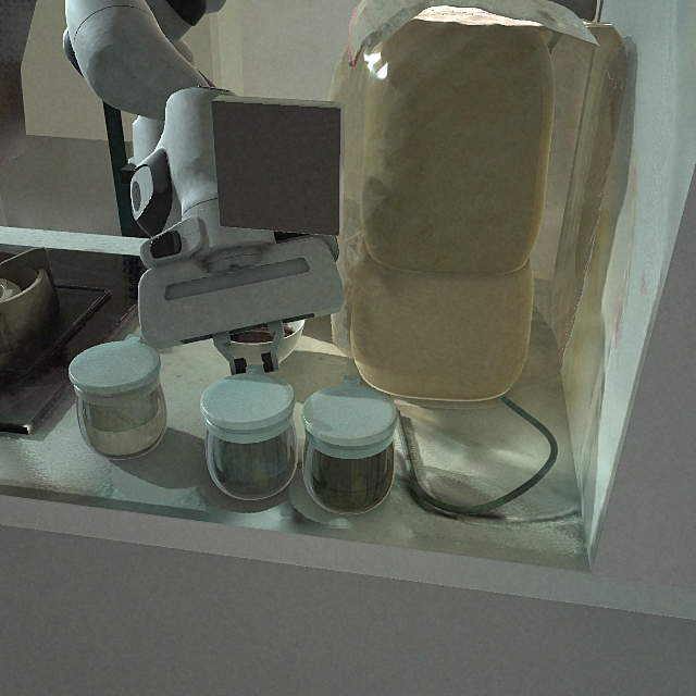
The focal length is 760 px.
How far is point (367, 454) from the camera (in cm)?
65.6
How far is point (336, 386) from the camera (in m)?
0.71
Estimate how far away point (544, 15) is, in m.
0.68
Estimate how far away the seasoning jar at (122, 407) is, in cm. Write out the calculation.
Actual size ≈ 11.7 cm
Edges: (110, 342), (132, 457)
Apparent size = √((132 − 110)² + (457 − 342)²) = 117 px
Distance from the camera = focal length × actual size / apparent size = 760 × 11.7 / 117 = 76.0 cm
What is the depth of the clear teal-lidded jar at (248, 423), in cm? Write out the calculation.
Actual size ≈ 12.1 cm
Edges: (246, 370), (252, 500)
Apparent size = √((252 − 246)² + (500 − 370)²) = 130 px
Distance from the camera = focal length × actual size / apparent size = 760 × 12.1 / 130 = 70.7 cm
